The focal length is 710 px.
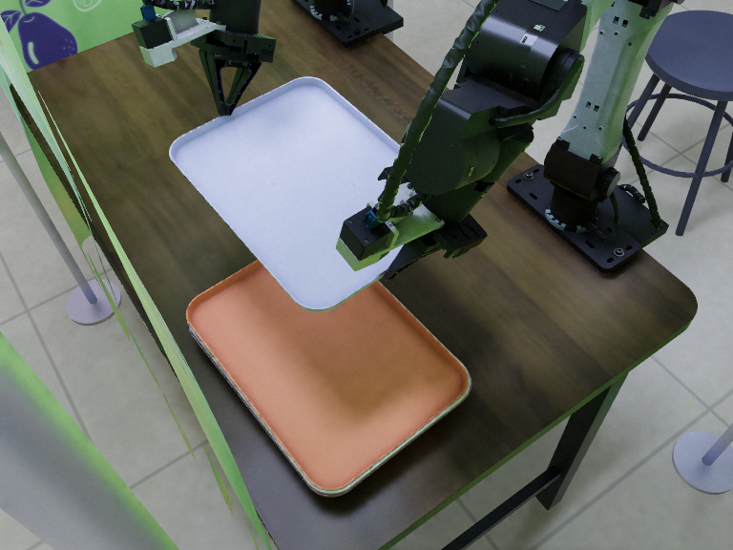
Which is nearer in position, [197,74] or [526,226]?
[526,226]

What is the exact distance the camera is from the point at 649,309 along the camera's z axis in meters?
0.913

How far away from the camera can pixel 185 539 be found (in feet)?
4.882

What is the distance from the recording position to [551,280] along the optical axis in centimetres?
94.6

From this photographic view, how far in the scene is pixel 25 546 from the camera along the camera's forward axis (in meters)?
1.489

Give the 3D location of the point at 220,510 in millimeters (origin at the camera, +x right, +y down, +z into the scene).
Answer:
(-311, 503, 1522)

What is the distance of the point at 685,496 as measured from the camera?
4.949 feet

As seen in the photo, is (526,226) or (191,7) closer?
(191,7)

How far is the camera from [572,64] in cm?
53.4

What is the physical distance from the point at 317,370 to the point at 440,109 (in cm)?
41.5

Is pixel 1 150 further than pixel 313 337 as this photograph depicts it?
Yes

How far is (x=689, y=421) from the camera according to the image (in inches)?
63.37

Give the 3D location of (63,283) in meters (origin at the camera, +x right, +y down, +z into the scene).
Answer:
(-0.811, 0.022, 1.905)

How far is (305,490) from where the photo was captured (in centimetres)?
78.5

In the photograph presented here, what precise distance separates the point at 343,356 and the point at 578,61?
45.0cm

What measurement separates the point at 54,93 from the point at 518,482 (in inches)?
46.96

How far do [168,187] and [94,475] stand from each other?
962 millimetres
